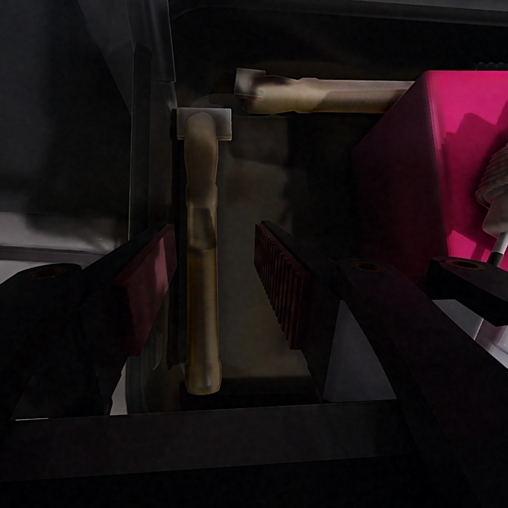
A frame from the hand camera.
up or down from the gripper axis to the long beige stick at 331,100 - Up.
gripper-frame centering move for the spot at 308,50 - 66 mm to the right, 111 mm up.
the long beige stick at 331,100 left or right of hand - Right.
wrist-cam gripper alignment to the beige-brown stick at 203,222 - 8 mm to the left, 4 mm up.
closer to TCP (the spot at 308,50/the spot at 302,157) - The spot at 302,157.
